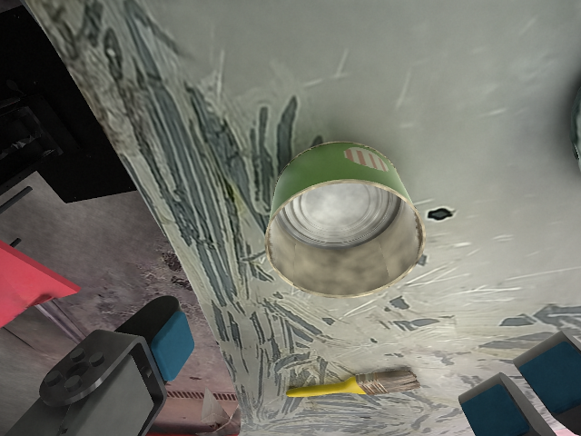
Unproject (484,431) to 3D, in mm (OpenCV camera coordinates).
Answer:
(85, 94, 129)

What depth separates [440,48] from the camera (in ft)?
0.538

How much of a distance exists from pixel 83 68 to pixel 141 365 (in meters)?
0.187

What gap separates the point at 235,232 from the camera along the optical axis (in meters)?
0.256

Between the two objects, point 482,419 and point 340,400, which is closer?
point 482,419

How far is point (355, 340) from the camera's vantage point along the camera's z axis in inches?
13.92

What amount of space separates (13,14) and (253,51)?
0.863m

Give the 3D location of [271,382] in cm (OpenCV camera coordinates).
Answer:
(-3.2, 27.0, 46.2)

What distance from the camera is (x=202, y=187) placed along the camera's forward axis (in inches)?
8.95

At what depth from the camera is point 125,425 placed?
0.288ft

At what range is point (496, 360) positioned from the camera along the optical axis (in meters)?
0.364

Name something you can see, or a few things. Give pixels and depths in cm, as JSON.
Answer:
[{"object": "yellow handled paint brush", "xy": [399, 383], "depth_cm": 39.5}, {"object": "small metal can", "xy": [339, 194], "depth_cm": 22.1}]

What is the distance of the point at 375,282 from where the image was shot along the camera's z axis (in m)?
0.212

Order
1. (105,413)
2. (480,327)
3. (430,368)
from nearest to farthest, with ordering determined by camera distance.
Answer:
(105,413)
(480,327)
(430,368)

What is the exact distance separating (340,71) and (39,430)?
201mm

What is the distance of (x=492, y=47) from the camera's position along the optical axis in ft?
0.534

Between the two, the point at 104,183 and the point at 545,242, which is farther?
the point at 104,183
